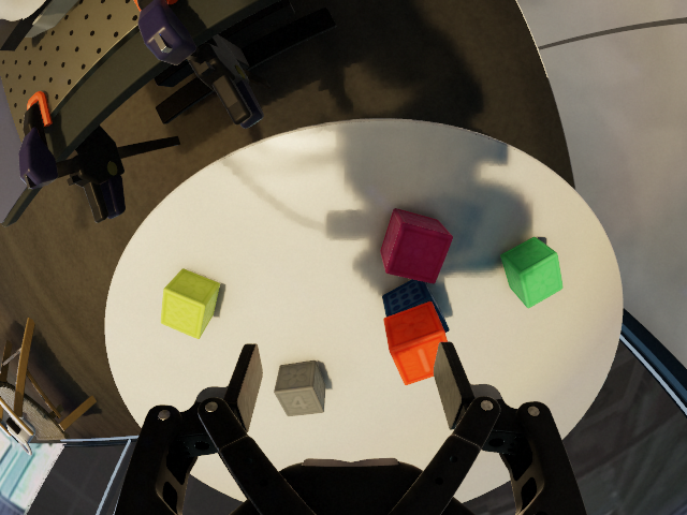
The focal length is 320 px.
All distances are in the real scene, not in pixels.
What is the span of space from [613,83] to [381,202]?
85.5cm

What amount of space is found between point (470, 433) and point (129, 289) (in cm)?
45.0

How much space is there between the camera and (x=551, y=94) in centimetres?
88.9

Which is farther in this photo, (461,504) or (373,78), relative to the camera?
(373,78)

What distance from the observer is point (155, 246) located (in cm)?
35.5

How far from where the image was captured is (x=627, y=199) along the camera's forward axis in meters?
0.729

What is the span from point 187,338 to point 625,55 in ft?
3.706

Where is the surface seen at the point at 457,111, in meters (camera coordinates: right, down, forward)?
(0.376, -0.481, 0.936)

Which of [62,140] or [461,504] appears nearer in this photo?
[461,504]

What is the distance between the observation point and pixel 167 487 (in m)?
0.081

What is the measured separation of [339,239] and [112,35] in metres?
0.331

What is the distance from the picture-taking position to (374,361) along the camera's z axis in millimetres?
426

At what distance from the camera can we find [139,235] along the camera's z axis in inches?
13.74

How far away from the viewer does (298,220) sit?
1.128 feet

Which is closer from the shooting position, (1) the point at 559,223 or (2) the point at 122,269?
(1) the point at 559,223

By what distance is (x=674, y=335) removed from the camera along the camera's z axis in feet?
2.029

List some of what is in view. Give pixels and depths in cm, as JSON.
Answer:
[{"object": "yellow-green cube", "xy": [196, 308], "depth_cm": 32.7}, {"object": "gray cube", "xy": [302, 386], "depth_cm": 37.9}, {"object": "orange cube", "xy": [413, 324], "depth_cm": 29.9}, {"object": "green cube", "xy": [543, 268], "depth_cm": 30.9}, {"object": "magenta cube", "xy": [409, 254], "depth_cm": 30.1}]

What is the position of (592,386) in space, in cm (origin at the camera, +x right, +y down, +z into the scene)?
(50.7, 26.4, 48.1)
